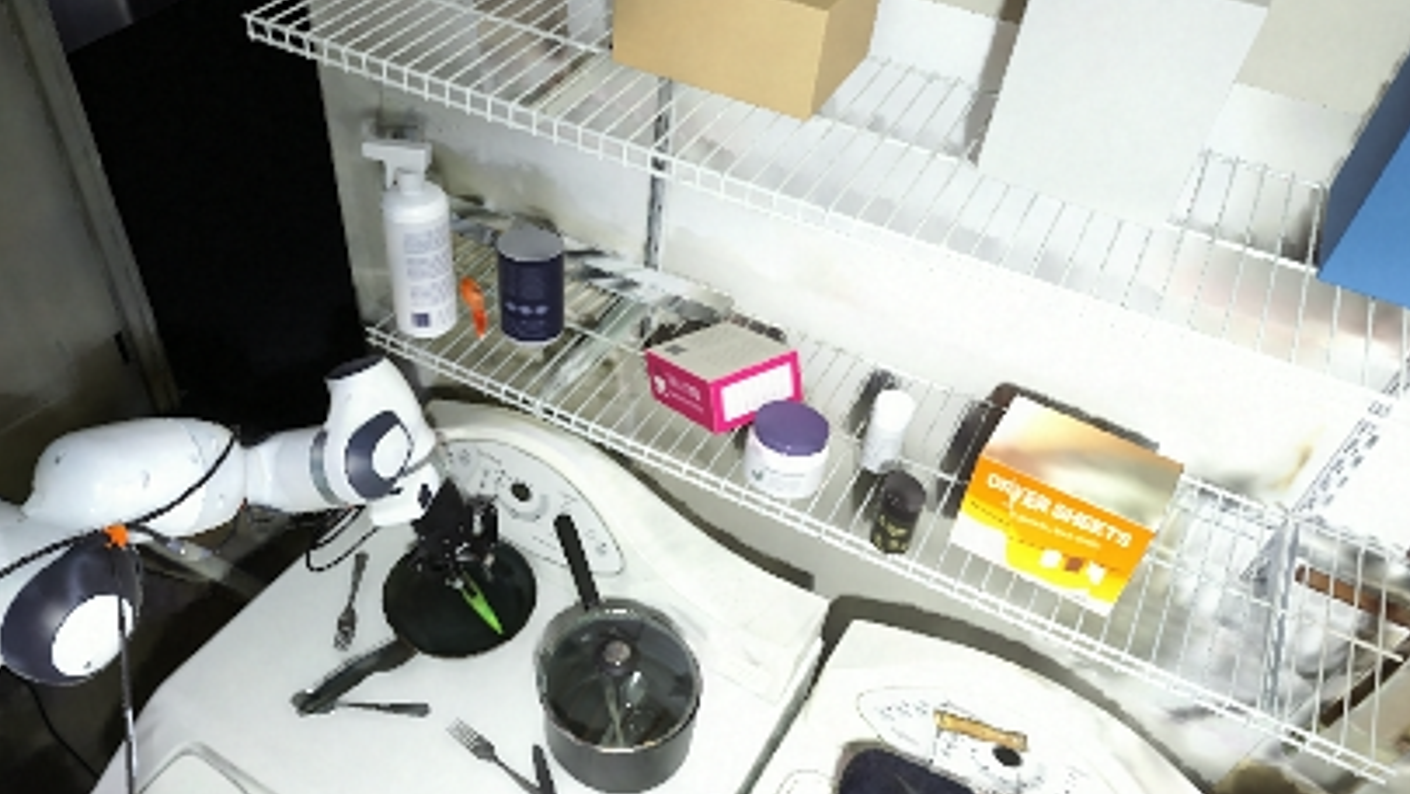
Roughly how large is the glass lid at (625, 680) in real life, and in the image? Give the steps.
True size ≈ 18.9 cm
Endpoints: (536, 680), (699, 680)
Apparent size = 699 - 536 = 163 px
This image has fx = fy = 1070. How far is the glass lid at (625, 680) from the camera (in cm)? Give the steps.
Depth = focal length * true size / apparent size = 1070 * 18.9 / 163 = 124.1 cm
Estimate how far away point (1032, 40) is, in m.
0.892
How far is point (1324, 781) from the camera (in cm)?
149.1
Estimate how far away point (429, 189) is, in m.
1.269
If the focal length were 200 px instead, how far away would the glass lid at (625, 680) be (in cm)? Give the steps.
Depth = focal length * true size / apparent size = 200 * 18.9 / 163 = 23.2 cm
